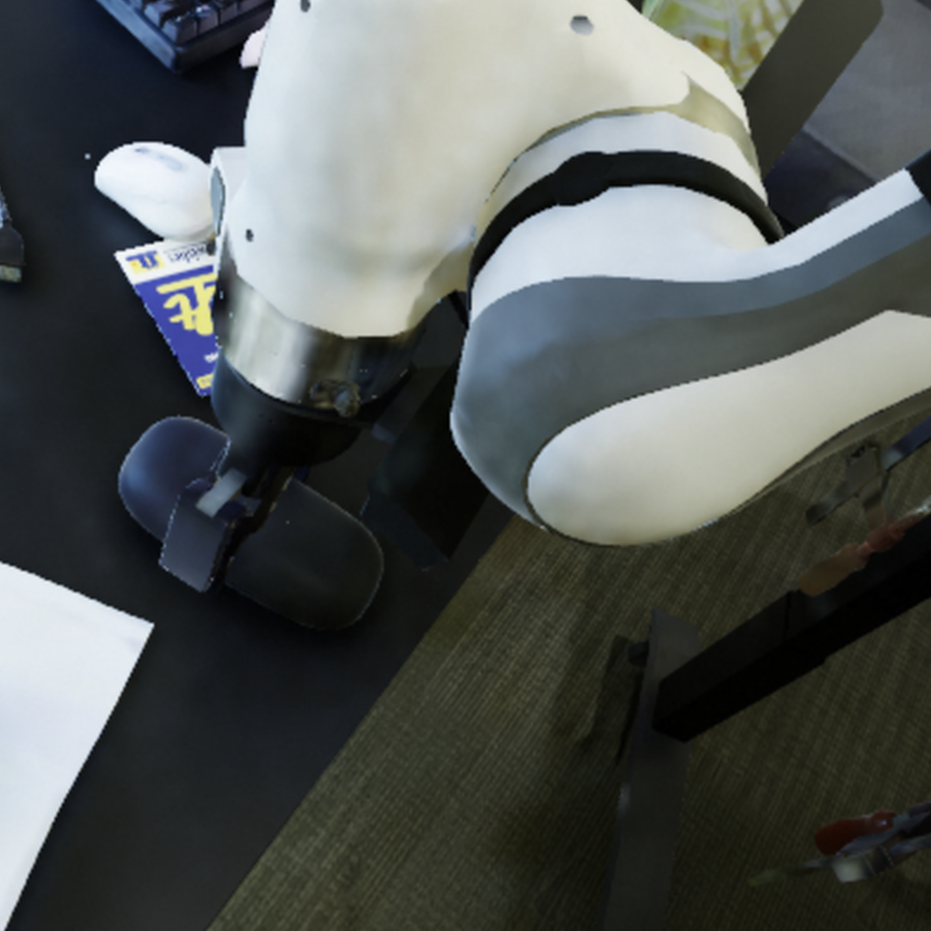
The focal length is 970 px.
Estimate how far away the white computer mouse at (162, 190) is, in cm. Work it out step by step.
True size ≈ 6.0 cm
Endpoints: (139, 220), (190, 154)
Apparent size = √((190 - 139)² + (220 - 154)²) = 83 px
Distance from the camera = focal length × true size / apparent size = 970 × 6.0 / 83 = 70.1 cm
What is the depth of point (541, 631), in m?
1.459
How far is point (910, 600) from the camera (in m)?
0.932
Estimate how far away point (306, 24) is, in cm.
27.4
